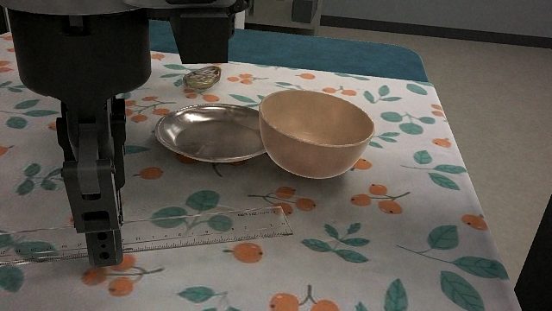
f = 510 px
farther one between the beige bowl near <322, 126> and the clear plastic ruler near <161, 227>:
The beige bowl.
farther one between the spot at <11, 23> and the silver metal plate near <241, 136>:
The silver metal plate near <241, 136>.
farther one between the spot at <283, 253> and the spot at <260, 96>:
The spot at <260, 96>.
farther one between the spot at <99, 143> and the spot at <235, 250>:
The spot at <235, 250>.
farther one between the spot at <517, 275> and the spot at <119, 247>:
The spot at <517, 275>.
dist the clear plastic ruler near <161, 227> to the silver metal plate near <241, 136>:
23.4 cm.
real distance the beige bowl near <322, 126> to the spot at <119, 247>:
29.6 cm.
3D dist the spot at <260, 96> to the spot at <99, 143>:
44.0 cm.
